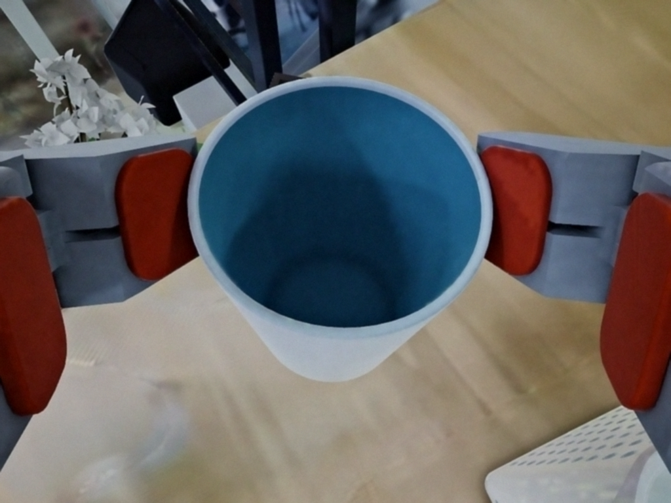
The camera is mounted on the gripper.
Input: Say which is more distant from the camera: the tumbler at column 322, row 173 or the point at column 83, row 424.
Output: the point at column 83, row 424
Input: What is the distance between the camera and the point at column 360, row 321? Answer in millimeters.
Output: 217 millimeters
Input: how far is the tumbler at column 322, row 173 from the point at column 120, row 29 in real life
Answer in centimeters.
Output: 136.5 centimeters
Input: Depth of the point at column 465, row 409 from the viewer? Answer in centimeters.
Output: 36.5 centimeters
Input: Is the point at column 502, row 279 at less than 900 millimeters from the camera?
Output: yes
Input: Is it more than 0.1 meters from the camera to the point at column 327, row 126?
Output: yes
